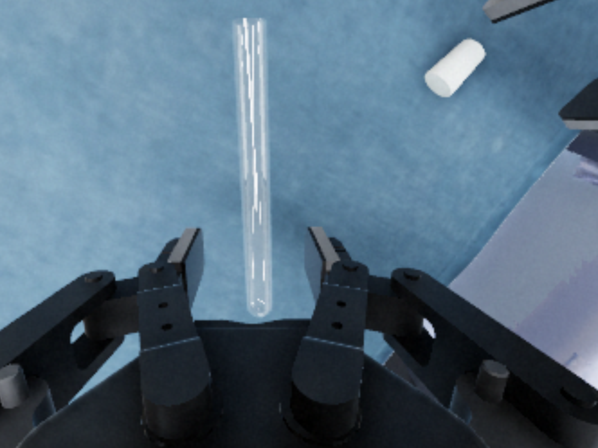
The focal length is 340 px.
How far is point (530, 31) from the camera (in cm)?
20.2
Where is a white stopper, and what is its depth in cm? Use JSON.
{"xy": [467, 56], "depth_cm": 19.1}
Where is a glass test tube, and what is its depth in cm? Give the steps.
Pixel: (260, 261)
Edges: (248, 18), (264, 316)
Span in the image = √((264 − 248)² + (316 − 18)²) = 298 px
Actual span ≈ 19.0 cm
Depth = focal length × actual span ÷ span in the image = 340 × 19.0 ÷ 298 = 21.7 cm
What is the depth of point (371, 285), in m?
0.112
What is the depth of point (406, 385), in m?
0.068
